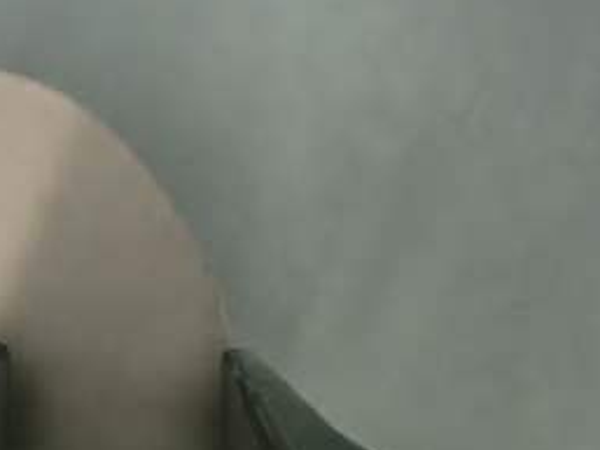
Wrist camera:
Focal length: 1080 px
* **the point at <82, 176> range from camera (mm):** 150
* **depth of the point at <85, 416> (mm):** 144
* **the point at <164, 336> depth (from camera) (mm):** 146
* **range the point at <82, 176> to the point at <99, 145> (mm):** 5
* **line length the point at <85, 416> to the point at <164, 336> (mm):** 15
